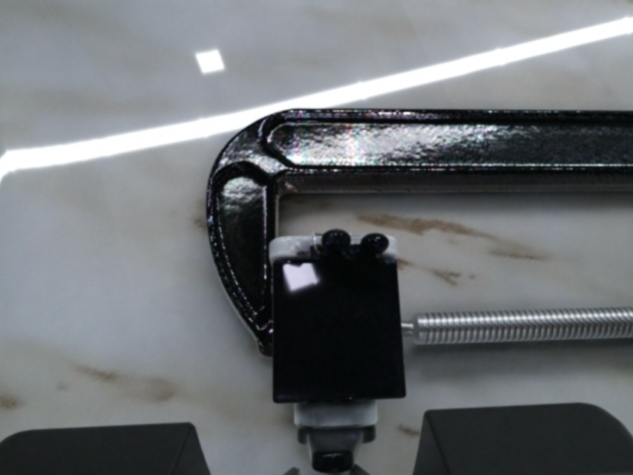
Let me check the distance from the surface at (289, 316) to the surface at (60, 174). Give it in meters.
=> roughly 0.182 metres
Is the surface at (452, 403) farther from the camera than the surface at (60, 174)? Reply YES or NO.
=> NO
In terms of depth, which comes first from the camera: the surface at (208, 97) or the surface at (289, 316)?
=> the surface at (289, 316)
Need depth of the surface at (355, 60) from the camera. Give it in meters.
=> roughly 0.299 metres
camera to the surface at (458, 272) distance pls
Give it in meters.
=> roughly 0.251 metres
